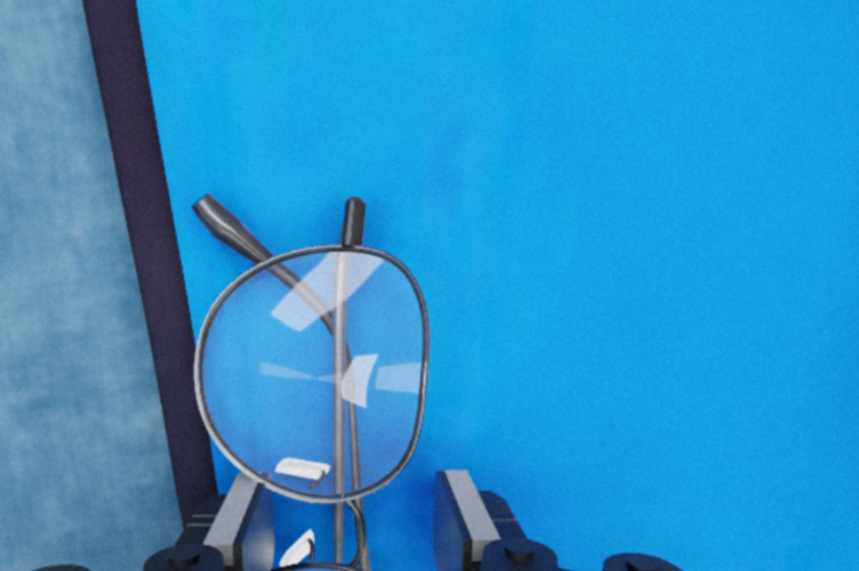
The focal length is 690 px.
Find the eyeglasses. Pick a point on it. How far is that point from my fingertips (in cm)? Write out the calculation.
Where the fingertips would meet: at (354, 522), depth ≈ 15.0 cm
Eyeglasses: at (358, 365), depth ≈ 13.3 cm
Forward = object depth − fingertip depth = 13.3 − 15.0 = -1.7 cm
Right of the fingertips ≈ 0.2 cm
Down from the fingertips ≈ -3.4 cm
Straight-line distance = √(forward² + right² + down²) = √((-1.7)² + 0.2² + (-3.4)²) = 3.8 cm
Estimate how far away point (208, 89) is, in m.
0.126
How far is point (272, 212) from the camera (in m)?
0.137
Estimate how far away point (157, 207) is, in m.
0.130
